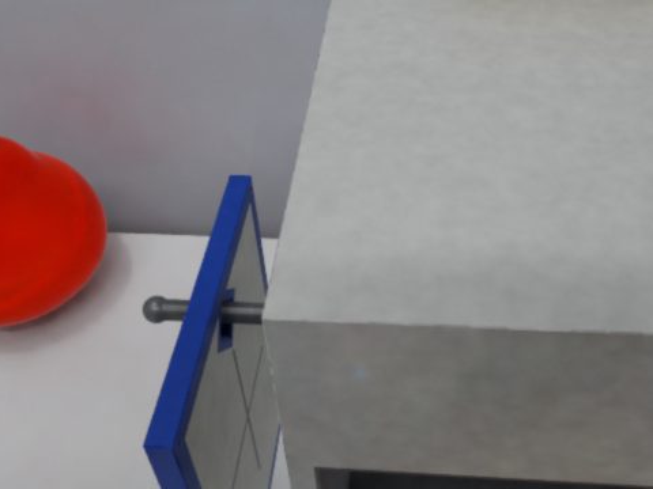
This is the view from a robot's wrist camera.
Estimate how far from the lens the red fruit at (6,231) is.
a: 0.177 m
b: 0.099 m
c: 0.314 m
c: 0.314 m

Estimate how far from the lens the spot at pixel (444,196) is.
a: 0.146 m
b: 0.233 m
a: 0.146 m

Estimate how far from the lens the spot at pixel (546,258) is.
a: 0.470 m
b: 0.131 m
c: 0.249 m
b: 0.131 m

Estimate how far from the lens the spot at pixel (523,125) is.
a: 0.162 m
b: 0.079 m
a: 0.162 m

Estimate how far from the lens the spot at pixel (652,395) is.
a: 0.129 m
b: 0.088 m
a: 0.129 m

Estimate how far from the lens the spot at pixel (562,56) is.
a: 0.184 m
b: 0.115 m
a: 0.184 m

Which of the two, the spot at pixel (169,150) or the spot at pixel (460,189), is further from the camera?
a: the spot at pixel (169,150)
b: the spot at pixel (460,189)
a: the spot at pixel (169,150)

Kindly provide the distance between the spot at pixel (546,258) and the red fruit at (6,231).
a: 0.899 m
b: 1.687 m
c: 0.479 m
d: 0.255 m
d: 0.255 m

